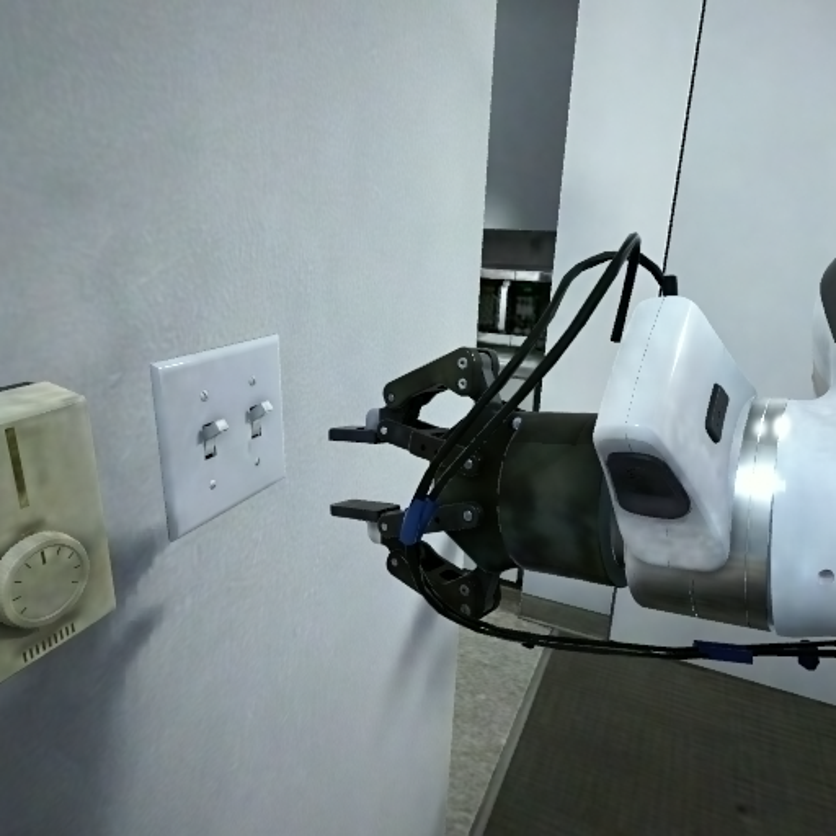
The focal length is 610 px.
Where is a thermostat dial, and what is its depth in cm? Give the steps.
Position in the image: (33, 601)
Edge pixels: (44, 531), (44, 625)
Size in pixels = 625 − 531 = 94 px
Actual size ≈ 4.0 cm
Distance = focal length × actual size / size in pixels = 610 × 4.0 / 94 = 26.0 cm
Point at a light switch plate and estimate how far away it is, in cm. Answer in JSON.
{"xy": [198, 402], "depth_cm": 37.6}
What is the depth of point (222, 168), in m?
0.371
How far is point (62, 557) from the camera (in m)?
0.258
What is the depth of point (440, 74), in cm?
61.9
